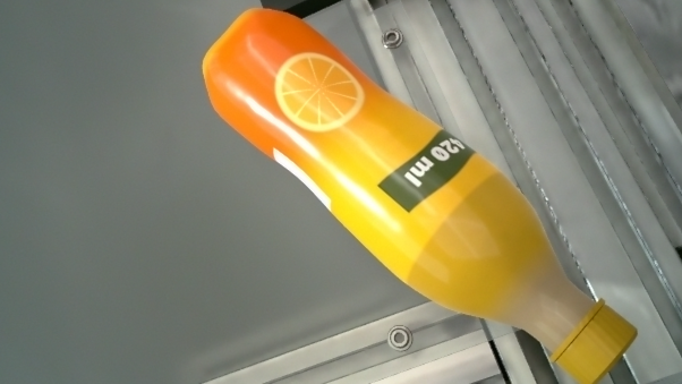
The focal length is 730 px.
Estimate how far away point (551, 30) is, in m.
0.374
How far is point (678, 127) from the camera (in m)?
0.355
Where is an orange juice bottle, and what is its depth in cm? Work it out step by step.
Pixel: (454, 206)
Endpoints: (225, 32), (573, 330)
Size in the image = √((573 − 225)² + (330 − 32)²) = 458 px
Physical size ≈ 19.7 cm
Depth = focal length × physical size ÷ size in the image = 730 × 19.7 ÷ 458 = 31.4 cm
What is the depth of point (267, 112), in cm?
33.5
